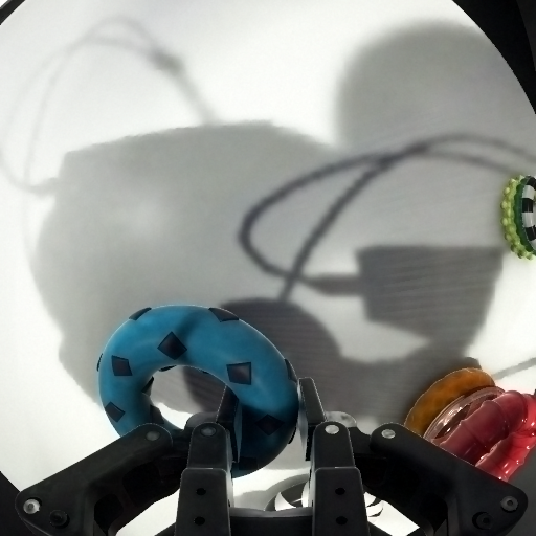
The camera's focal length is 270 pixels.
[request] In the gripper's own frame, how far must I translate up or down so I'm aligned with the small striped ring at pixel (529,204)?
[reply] up 10.4 centimetres
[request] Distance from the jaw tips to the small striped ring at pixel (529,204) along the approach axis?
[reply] 0.6 centimetres
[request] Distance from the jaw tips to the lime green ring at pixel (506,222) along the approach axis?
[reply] 2.8 centimetres
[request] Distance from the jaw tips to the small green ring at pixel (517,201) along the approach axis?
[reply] 1.7 centimetres
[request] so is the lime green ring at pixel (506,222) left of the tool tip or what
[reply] nope
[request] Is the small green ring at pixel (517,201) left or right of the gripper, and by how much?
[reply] right 17.4 centimetres
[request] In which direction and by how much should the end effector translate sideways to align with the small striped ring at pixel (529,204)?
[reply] right 17.5 centimetres
